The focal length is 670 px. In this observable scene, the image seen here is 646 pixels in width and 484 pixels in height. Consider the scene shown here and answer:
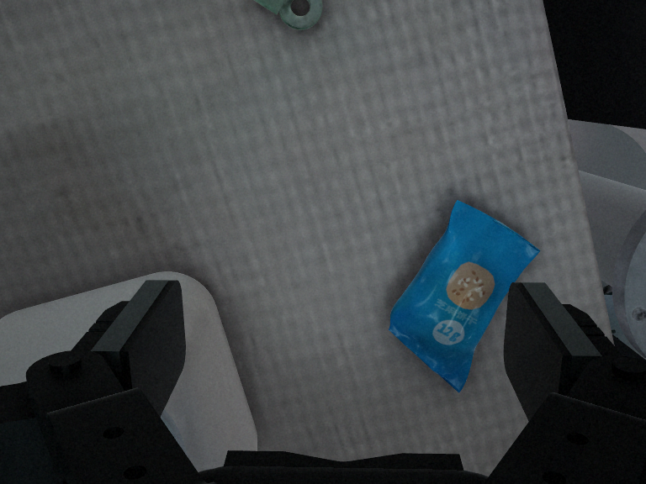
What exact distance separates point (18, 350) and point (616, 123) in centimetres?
43.0

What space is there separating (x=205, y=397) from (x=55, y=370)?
0.583 feet

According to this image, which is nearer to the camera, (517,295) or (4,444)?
(4,444)

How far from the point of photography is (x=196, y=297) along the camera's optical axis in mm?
340

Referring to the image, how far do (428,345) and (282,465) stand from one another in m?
0.296

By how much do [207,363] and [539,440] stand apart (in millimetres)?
235

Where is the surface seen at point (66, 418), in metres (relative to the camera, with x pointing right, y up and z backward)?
(-0.033, -0.022, -0.085)

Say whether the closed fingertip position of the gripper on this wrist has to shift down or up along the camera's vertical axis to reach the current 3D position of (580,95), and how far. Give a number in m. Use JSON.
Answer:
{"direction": "up", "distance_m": 0.137}

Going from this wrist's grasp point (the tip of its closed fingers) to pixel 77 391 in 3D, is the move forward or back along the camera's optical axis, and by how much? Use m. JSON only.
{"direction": "back", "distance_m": 0.054}

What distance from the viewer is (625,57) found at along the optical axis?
0.463 metres

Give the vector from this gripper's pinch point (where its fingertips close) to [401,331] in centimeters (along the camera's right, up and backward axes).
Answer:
(3.9, -3.3, -21.9)

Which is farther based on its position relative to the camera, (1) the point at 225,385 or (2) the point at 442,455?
(1) the point at 225,385

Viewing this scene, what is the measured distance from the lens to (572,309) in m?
0.141

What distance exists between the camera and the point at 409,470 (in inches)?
3.35

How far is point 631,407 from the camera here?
0.096m

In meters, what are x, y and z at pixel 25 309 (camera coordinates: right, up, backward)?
(-0.159, -0.036, -0.359)

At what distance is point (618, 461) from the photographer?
3.01 inches

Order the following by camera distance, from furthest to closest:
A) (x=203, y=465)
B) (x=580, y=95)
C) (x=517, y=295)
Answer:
(x=580, y=95) → (x=203, y=465) → (x=517, y=295)

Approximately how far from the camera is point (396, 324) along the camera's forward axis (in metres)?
0.372

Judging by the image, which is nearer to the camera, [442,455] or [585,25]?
[442,455]

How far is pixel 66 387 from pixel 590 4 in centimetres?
49.9

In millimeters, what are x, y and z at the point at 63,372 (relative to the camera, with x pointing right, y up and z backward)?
(-41, -21, -106)

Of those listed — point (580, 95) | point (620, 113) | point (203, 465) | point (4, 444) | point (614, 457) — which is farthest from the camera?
point (580, 95)

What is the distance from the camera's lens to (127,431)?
8.3 centimetres

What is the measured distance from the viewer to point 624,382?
0.337 ft

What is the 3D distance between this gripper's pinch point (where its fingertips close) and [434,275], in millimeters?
212
